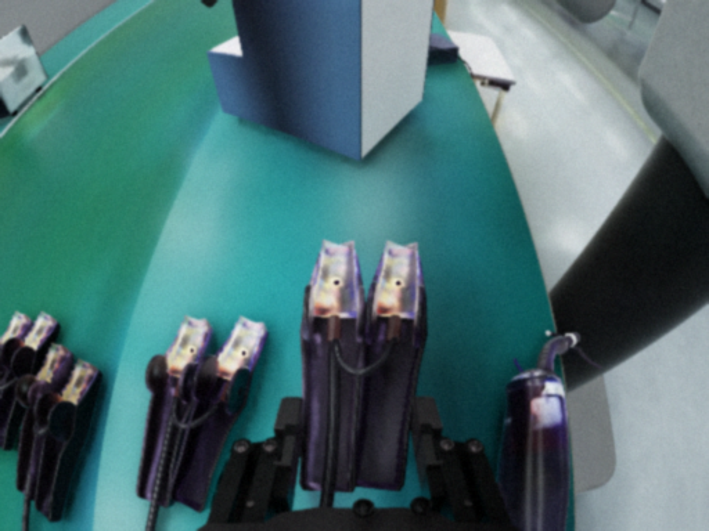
The dark purple clamp at pixel (349, 415) sits 5.8 inches from the camera.
Measured from the camera, the dark electric screwdriver at pixel (539, 433) is 5.8 inches away.
Of pixel (474, 125) and pixel (621, 268), the camera is closer to pixel (621, 268).
Pixel (427, 24) lies at roughly 10.5 inches from the camera.
Pixel (231, 224) sits 10.6 inches from the camera.
